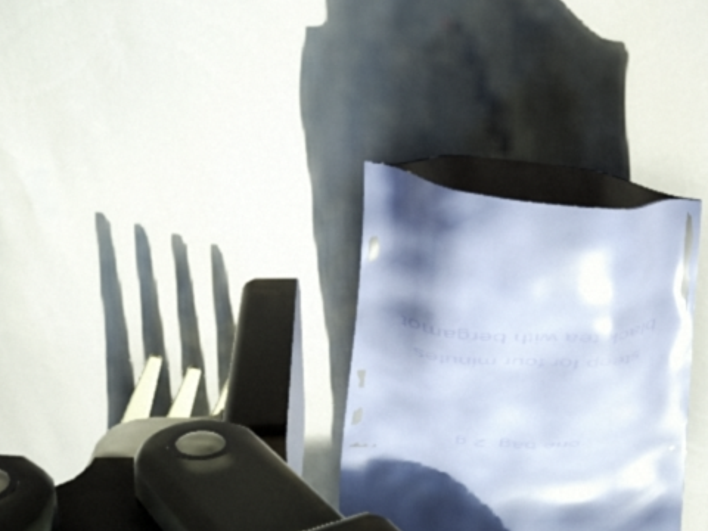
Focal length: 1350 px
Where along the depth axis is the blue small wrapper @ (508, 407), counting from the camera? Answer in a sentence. The picture puts the blue small wrapper @ (508, 407) at a depth of 210 millimetres.
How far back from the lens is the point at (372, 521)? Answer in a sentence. The point at (372, 521) lies at roughly 102 millimetres from the camera.
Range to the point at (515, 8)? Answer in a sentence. The point at (515, 8) has a depth from the camera of 198 millimetres.
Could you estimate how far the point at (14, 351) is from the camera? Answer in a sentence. Seen from the camera, the point at (14, 351) lies at a depth of 221 millimetres.
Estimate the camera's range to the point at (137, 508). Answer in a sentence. The camera sees the point at (137, 508) at a depth of 121 millimetres.
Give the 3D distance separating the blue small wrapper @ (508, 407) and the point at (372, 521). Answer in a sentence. The distance from the blue small wrapper @ (508, 407) to the point at (372, 521) is 110 millimetres.
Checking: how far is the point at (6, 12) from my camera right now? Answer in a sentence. The camera is separated from the point at (6, 12) by 199 millimetres.
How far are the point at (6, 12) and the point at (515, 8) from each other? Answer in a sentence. The 3D distance between the point at (6, 12) and the point at (515, 8) comes to 75 millimetres.
